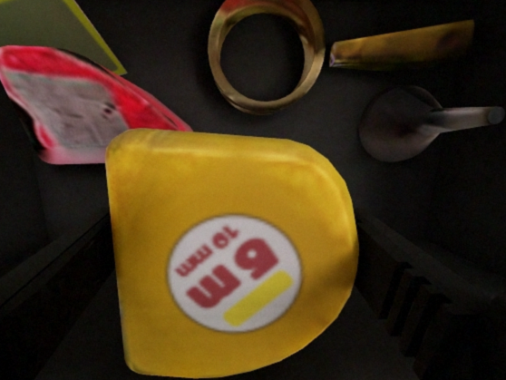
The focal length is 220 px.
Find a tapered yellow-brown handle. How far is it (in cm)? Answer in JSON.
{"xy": [407, 53], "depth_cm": 15.5}
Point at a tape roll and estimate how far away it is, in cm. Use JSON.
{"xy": [287, 0], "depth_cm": 15.1}
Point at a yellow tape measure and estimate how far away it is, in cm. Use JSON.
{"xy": [275, 275], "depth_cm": 5.7}
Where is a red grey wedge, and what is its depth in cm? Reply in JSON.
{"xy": [82, 127], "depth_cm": 13.7}
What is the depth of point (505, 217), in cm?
15.0
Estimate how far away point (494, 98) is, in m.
0.156
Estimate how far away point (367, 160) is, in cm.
19.6
